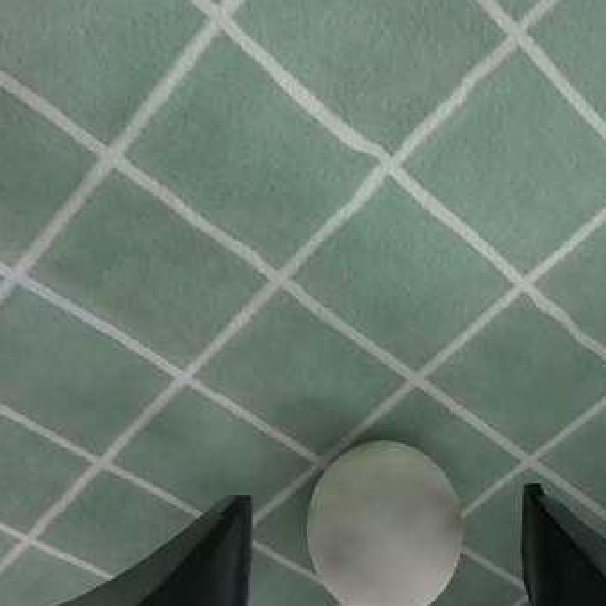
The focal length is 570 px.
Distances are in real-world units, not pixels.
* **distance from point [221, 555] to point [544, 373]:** 9 cm
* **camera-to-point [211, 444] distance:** 17 cm
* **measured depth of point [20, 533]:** 19 cm
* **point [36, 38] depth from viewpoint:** 11 cm
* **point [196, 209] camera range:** 13 cm
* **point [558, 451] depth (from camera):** 17 cm
